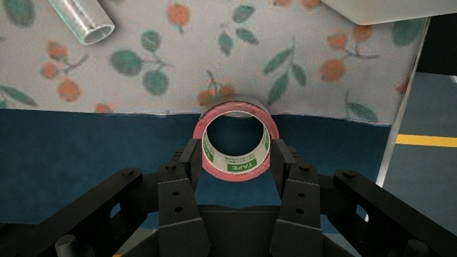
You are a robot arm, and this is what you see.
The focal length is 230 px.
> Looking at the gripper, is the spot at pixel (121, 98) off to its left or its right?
left
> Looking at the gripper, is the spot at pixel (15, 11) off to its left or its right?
left
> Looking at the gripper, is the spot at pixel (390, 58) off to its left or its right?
right
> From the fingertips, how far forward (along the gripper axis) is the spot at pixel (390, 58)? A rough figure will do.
roughly 15 centimeters
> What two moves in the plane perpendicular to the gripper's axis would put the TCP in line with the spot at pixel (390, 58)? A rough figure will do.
right 18 centimeters, up 6 centimeters
